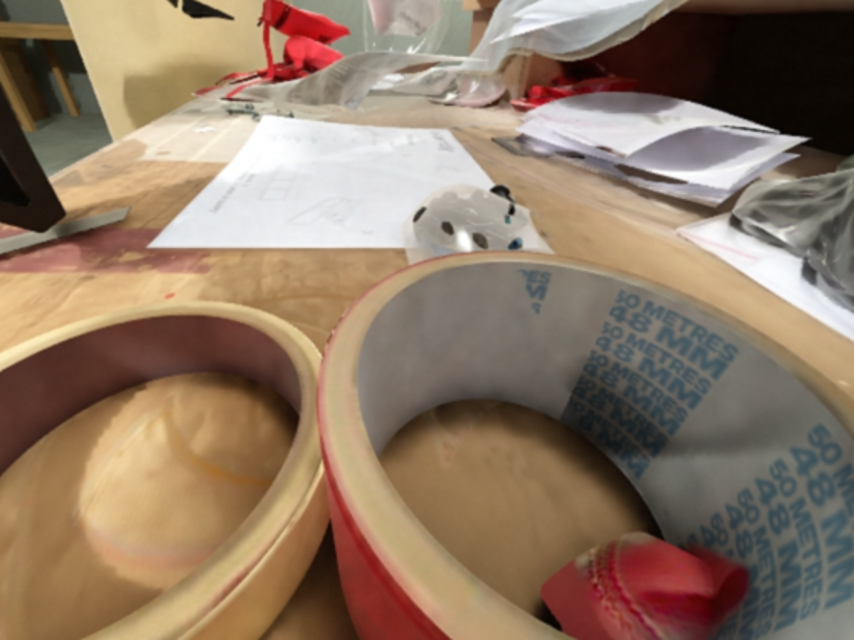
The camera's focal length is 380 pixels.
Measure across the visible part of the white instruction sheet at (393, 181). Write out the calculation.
True size ≈ 21.4 cm
Opposite edges: (211, 181), (492, 181)
Apparent size = 492 − 211 = 281 px
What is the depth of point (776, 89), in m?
0.511
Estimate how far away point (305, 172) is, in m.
0.304
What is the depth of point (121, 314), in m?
0.114
